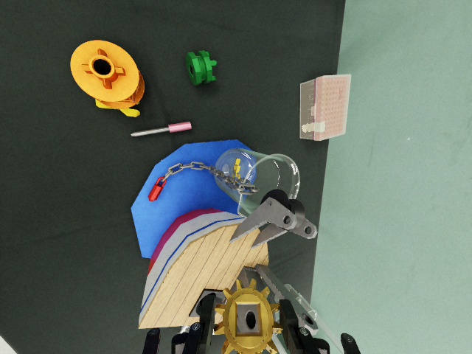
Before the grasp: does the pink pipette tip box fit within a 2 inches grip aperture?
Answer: no
